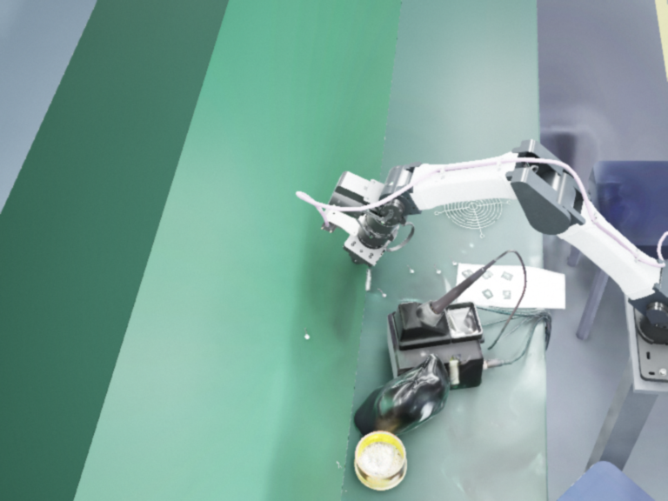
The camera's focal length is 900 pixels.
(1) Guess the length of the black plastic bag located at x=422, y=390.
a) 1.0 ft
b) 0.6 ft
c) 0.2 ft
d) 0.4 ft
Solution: b)
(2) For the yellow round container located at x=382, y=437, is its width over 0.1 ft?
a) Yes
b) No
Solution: a)
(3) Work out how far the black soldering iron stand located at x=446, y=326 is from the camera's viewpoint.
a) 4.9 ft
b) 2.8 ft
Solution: a)
